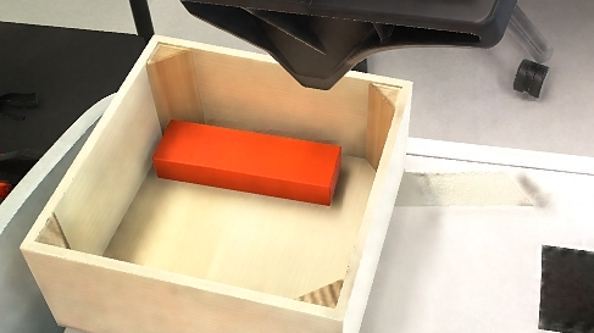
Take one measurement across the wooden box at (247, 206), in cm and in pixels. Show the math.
Physical size ≈ 13.8 cm
Edge pixels: (70, 164), (383, 239)
Size in pixels = √((383 − 70)² + (239 − 164)²) = 322 px
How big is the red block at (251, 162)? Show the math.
Physical size ≈ 9.2 cm
Edge pixels: (157, 147), (337, 176)
Size in pixels = √((337 − 157)² + (176 − 147)²) = 182 px
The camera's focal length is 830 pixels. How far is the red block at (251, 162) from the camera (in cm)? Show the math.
Depth = focal length × physical size ÷ size in pixels = 830 × 9.2 ÷ 182 = 42.0 cm
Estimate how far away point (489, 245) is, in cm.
40.8
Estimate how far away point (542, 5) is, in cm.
183.0
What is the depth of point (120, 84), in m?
0.655
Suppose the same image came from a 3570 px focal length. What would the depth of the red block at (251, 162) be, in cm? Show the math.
Depth = focal length × physical size ÷ size in pixels = 3570 × 9.2 ÷ 182 = 180.5 cm
